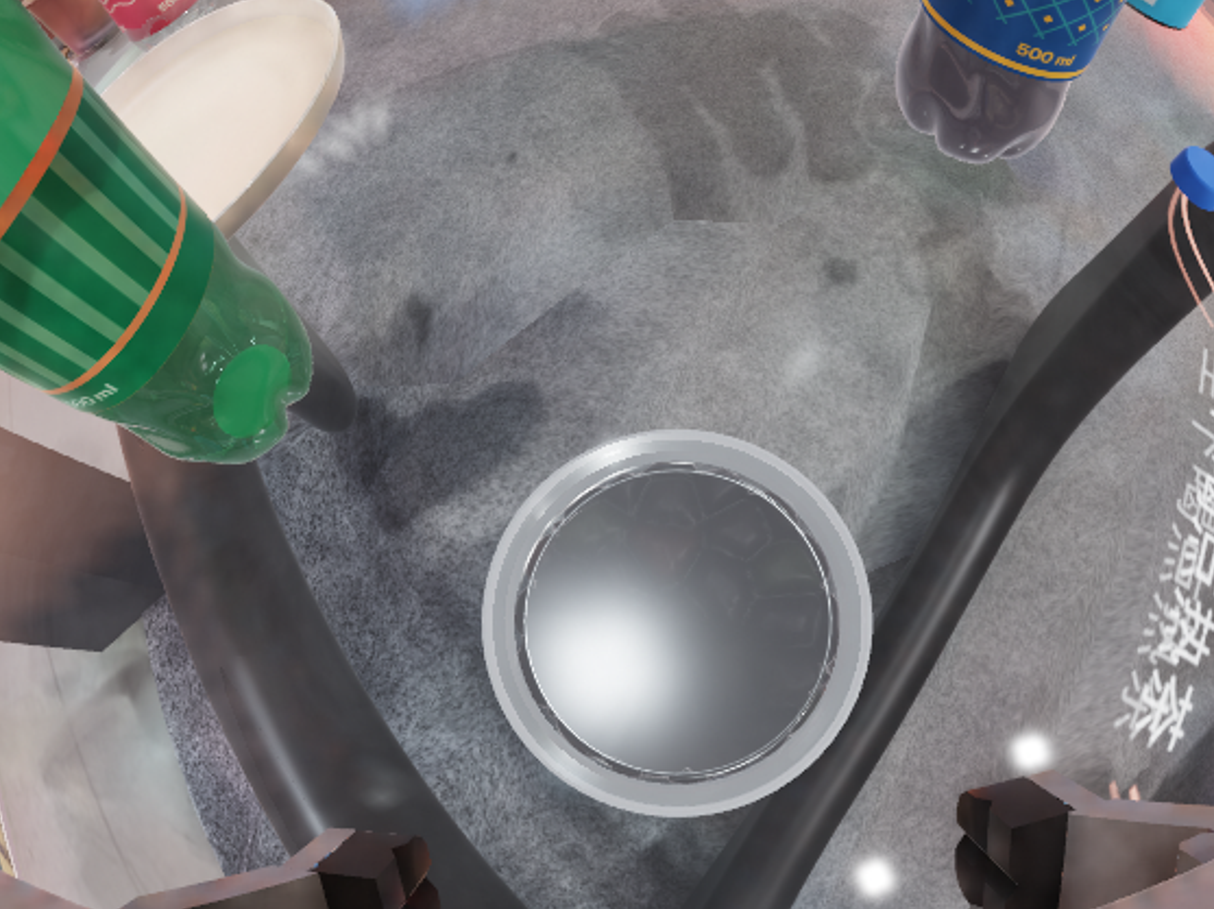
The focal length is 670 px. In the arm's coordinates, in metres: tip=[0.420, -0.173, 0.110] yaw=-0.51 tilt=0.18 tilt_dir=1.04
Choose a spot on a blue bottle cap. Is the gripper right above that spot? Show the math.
Blue bottle cap: pixel (1191, 171)
Where the gripper would land: (689, 769)
Gap right in the image ≈ 0.243 m
Gap up in the image ≈ 0.203 m
Image right, in the arm's axes = (cos(yaw), sin(yaw)) = (cos(-0.51), sin(-0.51)) = (0.873, -0.488)
Image up, in the arm's axes = (-sin(yaw), cos(yaw)) = (0.488, 0.873)
Move = gap right * image right + gap up * image up = 0.243 * (0.873, -0.488) + 0.203 * (0.488, 0.873) = (0.311, 0.059) m
Goal = tip + move = (0.420, -0.173) + (0.311, 0.059) = (0.731, -0.114) m
Length of the move = sqrt(0.311^2 + 0.059^2) = 0.317 m
Lined up (within 0.02 m)? 0.317 >= 0.02, so no
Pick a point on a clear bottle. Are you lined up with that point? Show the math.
Clear bottle: pixel (979, 35)
Where the gripper would land: (689, 769)
Gap right in the image ≈ 0.106 m
Gap up in the image ≈ 0.199 m
Image right, in the arm's axes = (cos(yaw), sin(yaw)) = (cos(-0.51), sin(-0.51)) = (0.873, -0.488)
Image up, in the arm's axes = (-sin(yaw), cos(yaw)) = (0.488, 0.873)
Move = gap right * image right + gap up * image up = 0.106 * (0.873, -0.488) + 0.199 * (0.488, 0.873) = (0.190, 0.122) m
Goal = tip + move = (0.420, -0.173) + (0.190, 0.122) = (0.610, -0.051) m
Length of the move = sqrt(0.190^2 + 0.122^2) = 0.226 m
Lined up (within 0.02 m)? 0.226 >= 0.02, so no
